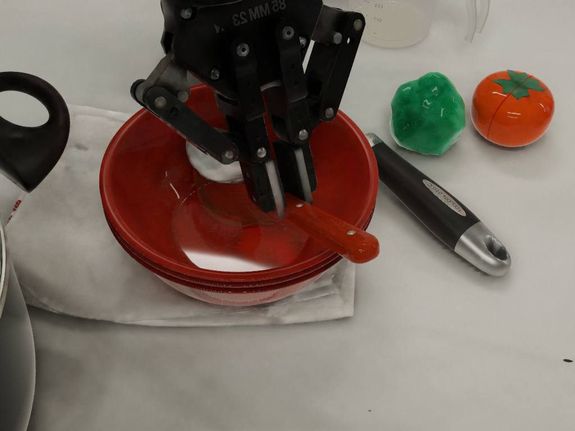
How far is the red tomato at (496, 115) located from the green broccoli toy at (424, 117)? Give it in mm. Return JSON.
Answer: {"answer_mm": 51}
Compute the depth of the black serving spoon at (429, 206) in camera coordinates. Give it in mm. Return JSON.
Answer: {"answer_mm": 534}
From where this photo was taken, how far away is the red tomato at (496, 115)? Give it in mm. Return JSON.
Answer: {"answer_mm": 581}
